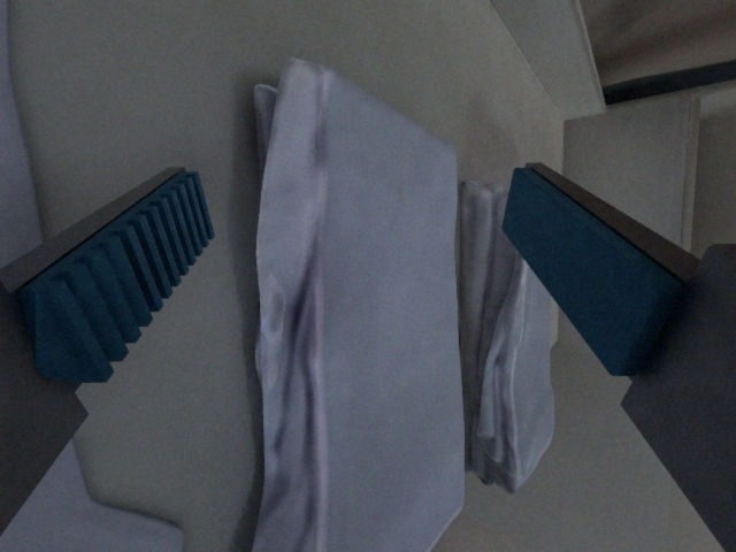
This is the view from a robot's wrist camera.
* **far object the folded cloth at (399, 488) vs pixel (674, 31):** Pixel (674, 31).
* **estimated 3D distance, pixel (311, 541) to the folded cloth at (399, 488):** 3.4 inches.
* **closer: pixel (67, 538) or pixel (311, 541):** Pixel (67, 538).
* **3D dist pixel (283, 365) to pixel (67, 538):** 4.2 inches.
